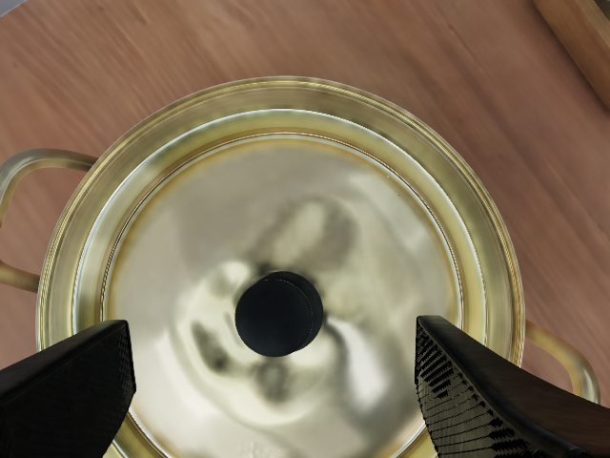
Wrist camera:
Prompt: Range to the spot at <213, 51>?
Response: I'd estimate 243 millimeters.

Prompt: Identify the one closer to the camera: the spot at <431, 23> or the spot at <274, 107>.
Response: The spot at <274, 107> is closer.

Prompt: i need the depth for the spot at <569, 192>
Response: 231 millimeters from the camera.

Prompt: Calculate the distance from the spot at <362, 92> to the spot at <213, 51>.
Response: Around 121 millimeters, point to point.

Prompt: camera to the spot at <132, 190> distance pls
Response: It's about 163 millimeters away.

